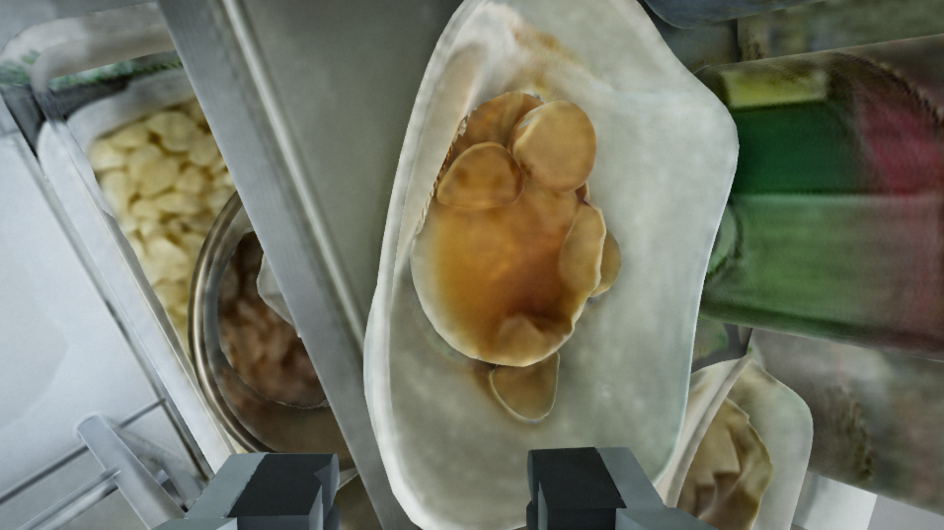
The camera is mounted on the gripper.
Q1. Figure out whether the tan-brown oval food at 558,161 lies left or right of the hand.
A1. Horizontally, the tan-brown oval food at 558,161 is offset from the gripper to the right.

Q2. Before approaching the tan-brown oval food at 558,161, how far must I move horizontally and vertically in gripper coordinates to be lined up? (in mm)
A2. To center the tan-brown oval food at 558,161 on the tool axis, the gripper moves 37 mm to the right and 49 mm up.

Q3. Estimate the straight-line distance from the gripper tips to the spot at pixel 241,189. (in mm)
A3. Distance from the fingertips to the spot at pixel 241,189: 105 mm.

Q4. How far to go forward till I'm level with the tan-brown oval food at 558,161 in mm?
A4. For the fingertips to be even with the tan-brown oval food at 558,161, the arm must advance 95 mm.

